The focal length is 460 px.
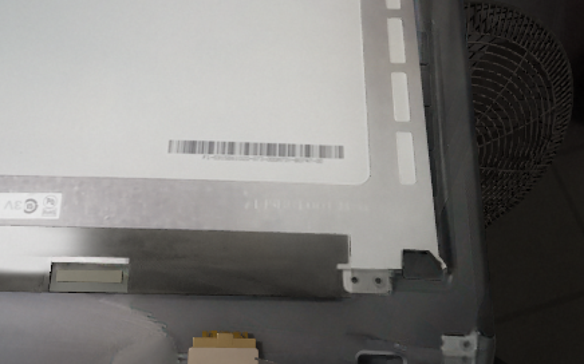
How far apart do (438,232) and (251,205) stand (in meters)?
0.069

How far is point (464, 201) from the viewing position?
178 mm

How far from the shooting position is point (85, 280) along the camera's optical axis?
14.7cm

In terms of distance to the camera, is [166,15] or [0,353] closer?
[0,353]

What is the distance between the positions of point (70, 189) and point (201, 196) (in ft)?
0.150

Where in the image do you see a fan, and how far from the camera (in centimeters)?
(501, 146), 86.7 centimeters

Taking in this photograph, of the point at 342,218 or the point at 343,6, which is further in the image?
the point at 343,6

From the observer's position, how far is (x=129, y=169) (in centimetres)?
16.0

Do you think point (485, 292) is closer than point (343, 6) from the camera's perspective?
Yes

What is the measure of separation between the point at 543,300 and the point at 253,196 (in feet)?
3.742

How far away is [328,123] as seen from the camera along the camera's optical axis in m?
0.177

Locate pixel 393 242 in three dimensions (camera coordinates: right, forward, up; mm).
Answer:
(34, 166, -21)

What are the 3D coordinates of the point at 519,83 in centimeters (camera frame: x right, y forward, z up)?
(37.6, 82.5, 16.5)

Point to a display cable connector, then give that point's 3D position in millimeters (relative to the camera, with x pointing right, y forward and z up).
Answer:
[236,351], at (-18, 147, -54)

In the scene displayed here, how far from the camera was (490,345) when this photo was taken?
16.4 centimetres

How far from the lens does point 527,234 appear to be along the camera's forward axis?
115.4cm

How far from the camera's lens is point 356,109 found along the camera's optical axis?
0.180 m

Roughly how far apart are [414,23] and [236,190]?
0.332ft

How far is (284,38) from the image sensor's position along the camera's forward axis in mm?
185
